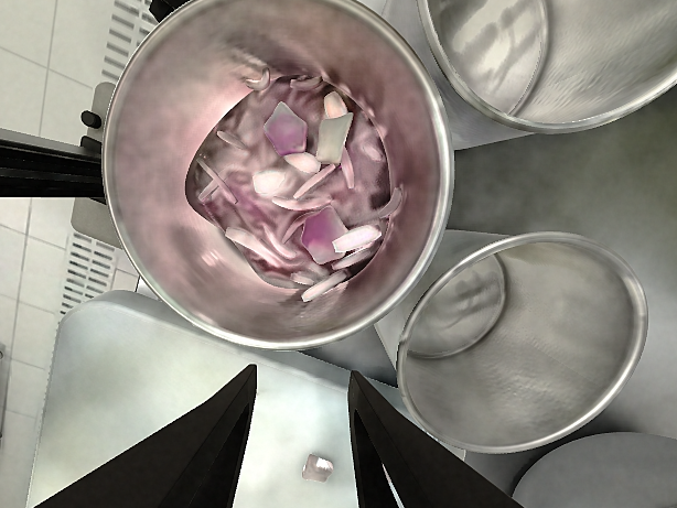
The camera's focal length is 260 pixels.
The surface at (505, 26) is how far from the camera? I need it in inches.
7.6 inches.
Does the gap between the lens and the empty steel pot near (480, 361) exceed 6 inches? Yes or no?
Yes.
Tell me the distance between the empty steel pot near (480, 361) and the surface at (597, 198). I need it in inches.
5.8 inches.
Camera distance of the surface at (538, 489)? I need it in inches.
9.4 inches.
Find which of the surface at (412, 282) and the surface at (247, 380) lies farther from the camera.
The surface at (412, 282).
